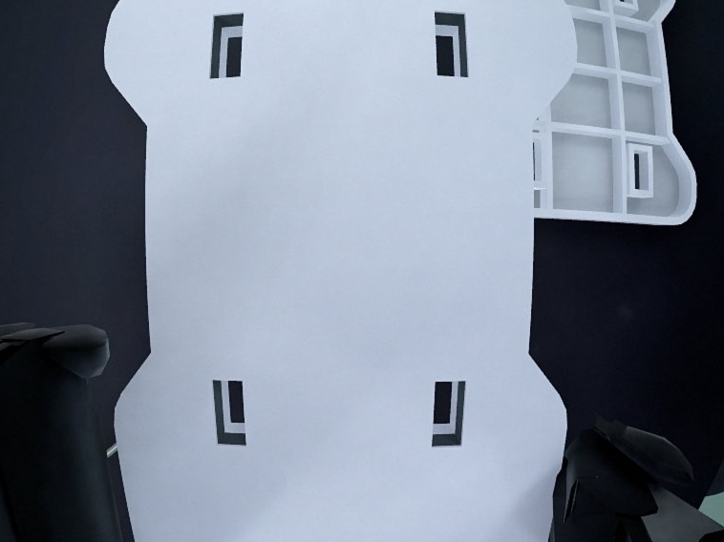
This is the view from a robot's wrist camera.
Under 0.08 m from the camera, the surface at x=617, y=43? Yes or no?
No
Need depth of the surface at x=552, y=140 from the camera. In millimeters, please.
Around 118 mm
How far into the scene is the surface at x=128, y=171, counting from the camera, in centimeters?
Around 11.9 cm
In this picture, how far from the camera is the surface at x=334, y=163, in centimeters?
Around 6.5 cm
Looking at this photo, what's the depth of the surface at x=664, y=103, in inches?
Around 4.4 in
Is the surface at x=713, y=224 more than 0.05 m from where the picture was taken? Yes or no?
Yes
